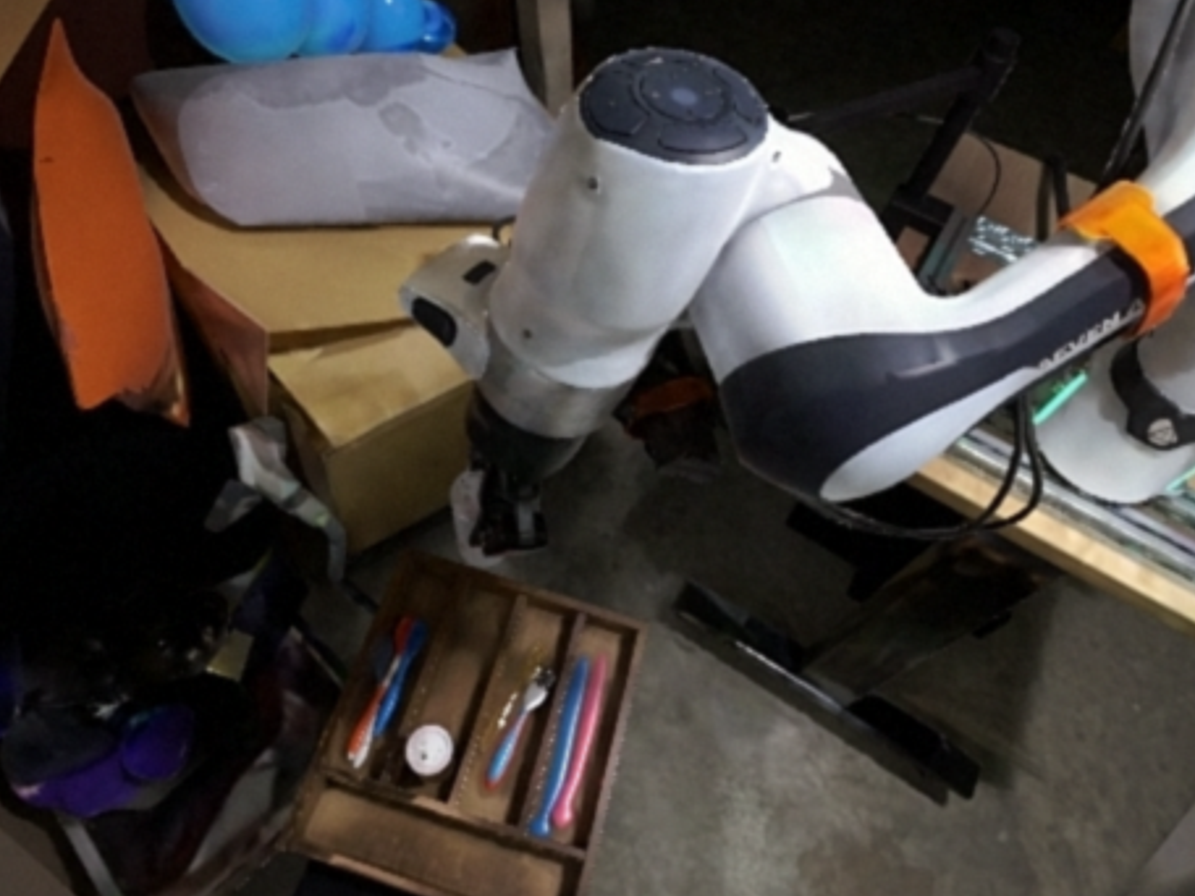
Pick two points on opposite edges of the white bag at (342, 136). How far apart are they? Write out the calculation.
True size: about 18.3 cm
Edges: (340, 55), (345, 224)
Size in pixels = sqrt((345 - 340)^2 + (224 - 55)^2) = 169 px
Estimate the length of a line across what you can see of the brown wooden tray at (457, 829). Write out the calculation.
True size: about 28.7 cm
Edges: (340, 692), (611, 788)
Size in pixels = sqrt((611 - 340)^2 + (788 - 692)^2) = 288 px
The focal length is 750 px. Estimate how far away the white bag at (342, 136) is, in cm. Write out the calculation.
Distance = focal length * true size / size in pixels = 750 * 18.3 / 169 = 81.2 cm
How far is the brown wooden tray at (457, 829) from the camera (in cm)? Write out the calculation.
Distance = focal length * true size / size in pixels = 750 * 28.7 / 288 = 74.7 cm
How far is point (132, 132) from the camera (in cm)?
94.2
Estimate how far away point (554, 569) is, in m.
1.64
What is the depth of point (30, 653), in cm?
100.7
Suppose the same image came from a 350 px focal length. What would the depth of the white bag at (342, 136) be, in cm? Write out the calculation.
Distance = focal length * true size / size in pixels = 350 * 18.3 / 169 = 37.9 cm
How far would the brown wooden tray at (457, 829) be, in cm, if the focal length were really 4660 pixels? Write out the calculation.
Distance = focal length * true size / size in pixels = 4660 * 28.7 / 288 = 464.4 cm
